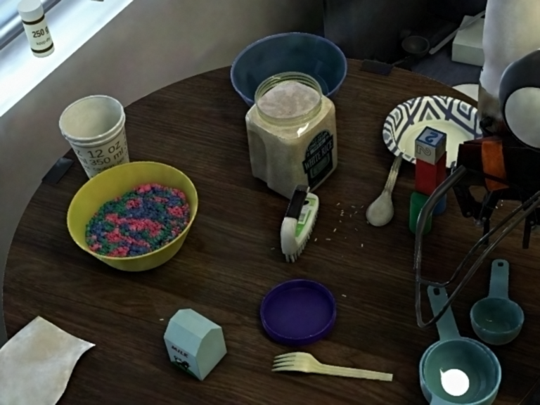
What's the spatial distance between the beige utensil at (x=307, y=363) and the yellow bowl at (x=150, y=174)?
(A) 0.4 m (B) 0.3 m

(A) 0.4 m

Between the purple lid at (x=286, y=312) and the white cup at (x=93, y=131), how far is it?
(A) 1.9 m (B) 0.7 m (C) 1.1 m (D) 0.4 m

(D) 0.4 m

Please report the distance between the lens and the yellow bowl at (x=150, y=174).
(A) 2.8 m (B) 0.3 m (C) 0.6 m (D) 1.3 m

(D) 1.3 m

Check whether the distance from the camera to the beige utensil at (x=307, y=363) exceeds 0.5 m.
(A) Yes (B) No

(A) Yes

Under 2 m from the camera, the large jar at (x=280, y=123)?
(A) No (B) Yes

(B) Yes

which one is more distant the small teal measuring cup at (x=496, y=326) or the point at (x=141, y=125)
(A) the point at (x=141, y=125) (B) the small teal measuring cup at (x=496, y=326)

(A) the point at (x=141, y=125)

